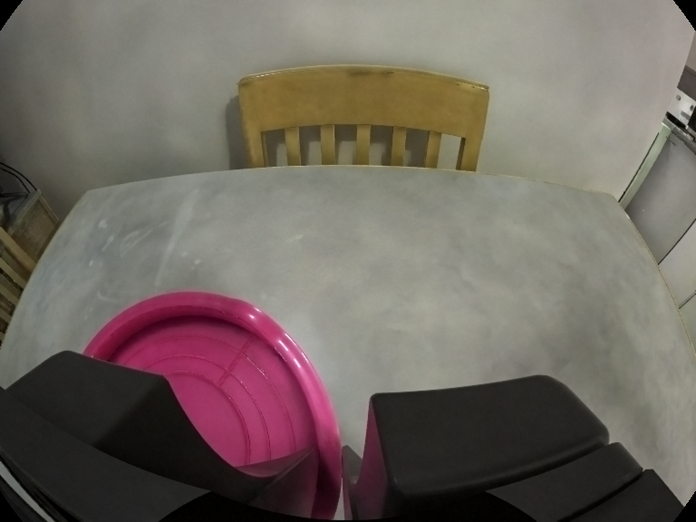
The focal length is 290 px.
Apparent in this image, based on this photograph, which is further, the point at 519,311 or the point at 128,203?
the point at 128,203

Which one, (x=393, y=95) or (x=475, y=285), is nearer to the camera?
(x=475, y=285)

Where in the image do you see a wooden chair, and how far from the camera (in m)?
(24, 256), 0.475 m

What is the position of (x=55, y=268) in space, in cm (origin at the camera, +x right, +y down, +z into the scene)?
(-51.6, 1.4, 31.9)

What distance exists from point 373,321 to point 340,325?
0.110 feet

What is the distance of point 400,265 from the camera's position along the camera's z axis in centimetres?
32.3

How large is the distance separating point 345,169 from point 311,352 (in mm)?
294

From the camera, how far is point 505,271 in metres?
0.316

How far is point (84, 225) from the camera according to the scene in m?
0.382

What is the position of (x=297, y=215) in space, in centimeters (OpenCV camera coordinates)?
(-6.7, -6.1, 37.4)

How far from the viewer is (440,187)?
0.413 meters

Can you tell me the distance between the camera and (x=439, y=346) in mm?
262

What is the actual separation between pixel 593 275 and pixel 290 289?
0.417 metres

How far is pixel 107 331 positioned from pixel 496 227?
0.435 metres

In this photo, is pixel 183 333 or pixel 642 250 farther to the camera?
pixel 642 250

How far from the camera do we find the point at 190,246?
1.123ft

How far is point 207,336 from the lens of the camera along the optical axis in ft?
0.501

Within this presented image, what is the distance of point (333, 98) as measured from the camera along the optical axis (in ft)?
1.384
